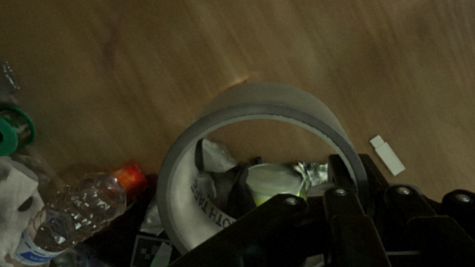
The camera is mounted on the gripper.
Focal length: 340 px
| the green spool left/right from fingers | left by 32cm |
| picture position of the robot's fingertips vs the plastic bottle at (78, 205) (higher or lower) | higher |
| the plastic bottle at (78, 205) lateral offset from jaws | left by 25cm |
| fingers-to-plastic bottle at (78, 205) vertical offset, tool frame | down by 12cm |
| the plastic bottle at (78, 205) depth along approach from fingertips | 17cm |
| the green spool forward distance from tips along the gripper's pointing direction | 20cm |
